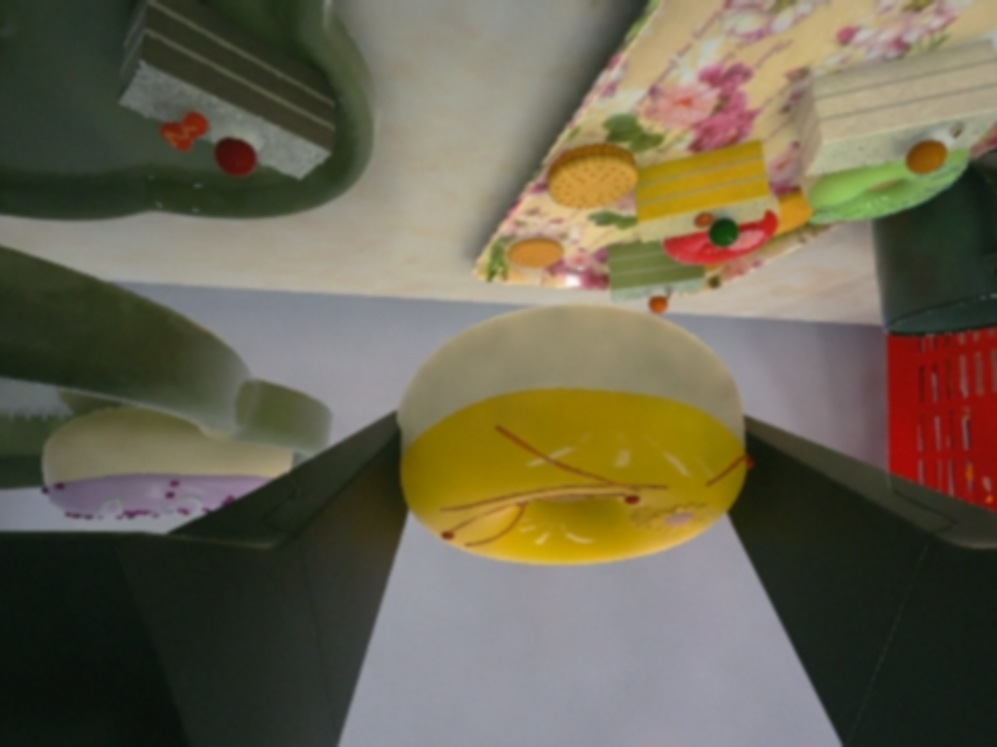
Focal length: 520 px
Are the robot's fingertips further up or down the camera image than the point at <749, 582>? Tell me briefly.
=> The robot's fingertips are further up in the camera image.
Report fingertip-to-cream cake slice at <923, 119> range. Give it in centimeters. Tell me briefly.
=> 21.9 centimeters away.
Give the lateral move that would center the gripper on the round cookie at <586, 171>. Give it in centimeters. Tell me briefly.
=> 3.1 centimeters to the right, roughly.
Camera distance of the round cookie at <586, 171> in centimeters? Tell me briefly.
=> About 26.4 centimeters.
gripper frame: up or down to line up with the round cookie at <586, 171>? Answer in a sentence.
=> Shift up.
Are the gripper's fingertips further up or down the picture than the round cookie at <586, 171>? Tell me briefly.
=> In the picture, the gripper's fingertips appear further down.
